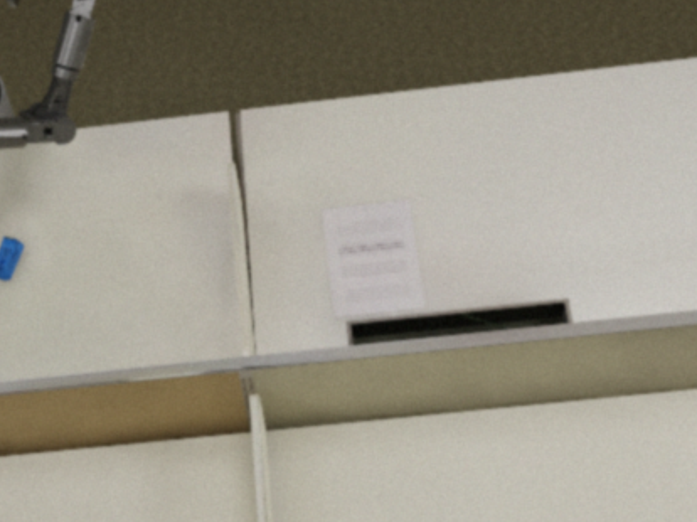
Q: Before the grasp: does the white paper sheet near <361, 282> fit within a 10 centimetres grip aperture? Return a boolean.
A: false
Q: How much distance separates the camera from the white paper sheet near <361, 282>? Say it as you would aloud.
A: four hundred eighteen centimetres
